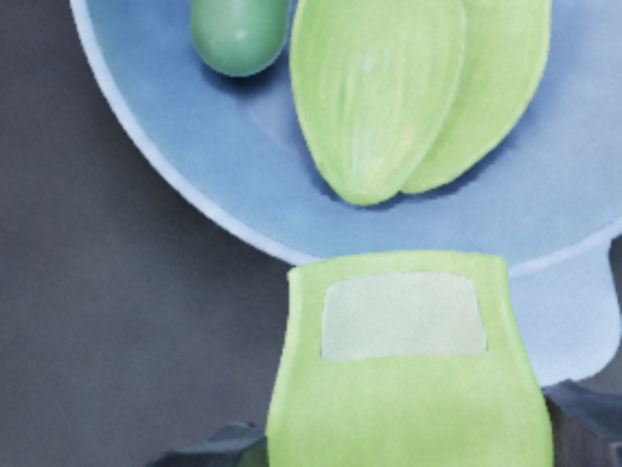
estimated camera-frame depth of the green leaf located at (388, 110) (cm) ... 23.9
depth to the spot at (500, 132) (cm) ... 23.9
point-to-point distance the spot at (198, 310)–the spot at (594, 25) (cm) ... 10.1
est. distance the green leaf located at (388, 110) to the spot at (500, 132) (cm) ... 2.3
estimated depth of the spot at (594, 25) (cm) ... 24.8
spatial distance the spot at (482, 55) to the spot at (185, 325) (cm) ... 8.2
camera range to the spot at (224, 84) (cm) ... 24.8
